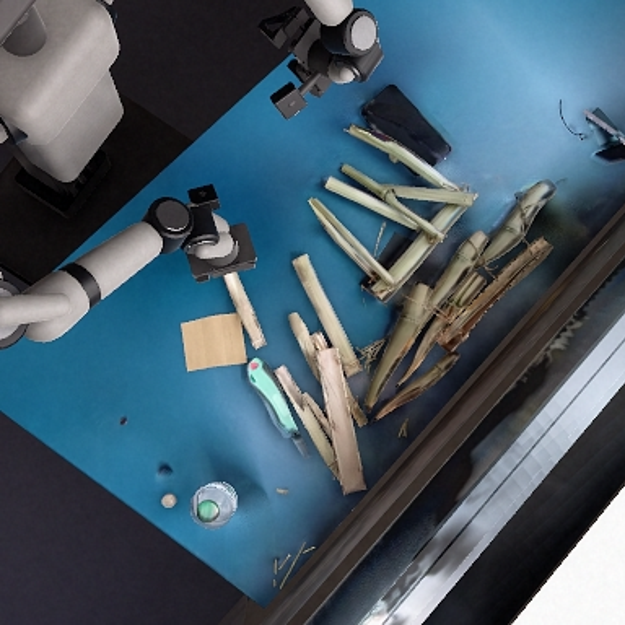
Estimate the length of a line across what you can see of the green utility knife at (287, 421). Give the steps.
True size ~ 18.9 cm
Opposite edges: (250, 361), (309, 457)
Size in pixels = sqrt((309 - 250)**2 + (457 - 361)**2) = 113 px
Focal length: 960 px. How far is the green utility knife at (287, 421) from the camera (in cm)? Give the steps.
Distance = focal length * true size / size in pixels = 960 * 18.9 / 113 = 160.6 cm
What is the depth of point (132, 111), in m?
2.20
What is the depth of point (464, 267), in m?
1.67
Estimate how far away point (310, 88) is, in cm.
145.4
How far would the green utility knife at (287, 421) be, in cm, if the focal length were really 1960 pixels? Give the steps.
Distance = focal length * true size / size in pixels = 1960 * 18.9 / 113 = 327.8 cm
